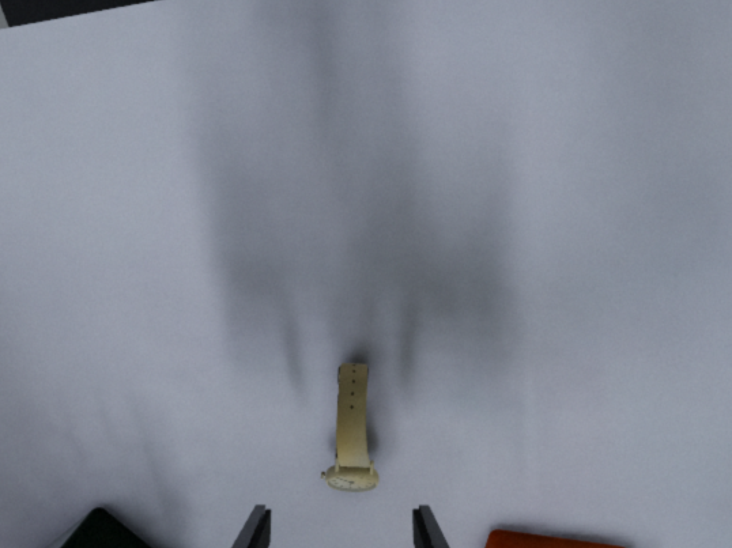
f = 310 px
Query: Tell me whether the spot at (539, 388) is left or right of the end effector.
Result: Going by the photo, right.
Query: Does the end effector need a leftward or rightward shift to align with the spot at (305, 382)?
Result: Left for the spot at (305, 382).
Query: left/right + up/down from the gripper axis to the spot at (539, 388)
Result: Aligning the claw with the spot at (539, 388) in the gripper's own frame takes 0.122 meters right and 0.036 meters up.
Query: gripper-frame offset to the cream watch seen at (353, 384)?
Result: It needs 0.005 meters right, 0.048 meters up and 0.028 meters forward.
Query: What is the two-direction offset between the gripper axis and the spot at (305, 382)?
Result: To center the spot at (305, 382) on the tool axis, the gripper moves 0.025 meters left and 0.040 meters up.
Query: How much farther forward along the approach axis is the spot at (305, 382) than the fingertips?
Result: About 0.065 meters, forward only.
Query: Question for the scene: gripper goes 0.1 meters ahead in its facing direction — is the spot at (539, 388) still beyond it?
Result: No.
